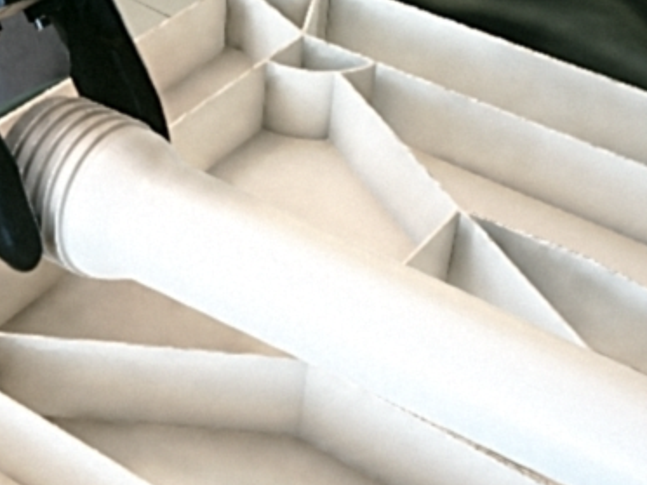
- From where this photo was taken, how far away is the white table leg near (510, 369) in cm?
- About 33.9cm
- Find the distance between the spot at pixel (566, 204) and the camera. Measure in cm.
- About 56.7cm
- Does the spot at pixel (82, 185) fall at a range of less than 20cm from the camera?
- No
